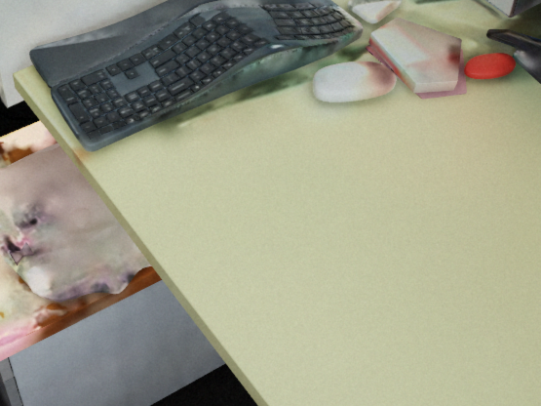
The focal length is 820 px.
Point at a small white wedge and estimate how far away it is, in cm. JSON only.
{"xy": [370, 10], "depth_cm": 118.4}
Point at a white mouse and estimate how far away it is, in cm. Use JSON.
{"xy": [343, 89], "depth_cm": 107.4}
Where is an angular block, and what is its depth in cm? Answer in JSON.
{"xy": [415, 65], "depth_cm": 111.0}
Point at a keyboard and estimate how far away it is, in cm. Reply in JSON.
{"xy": [117, 95], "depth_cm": 107.2}
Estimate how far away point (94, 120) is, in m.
1.045
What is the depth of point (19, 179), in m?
1.416
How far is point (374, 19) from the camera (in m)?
1.178
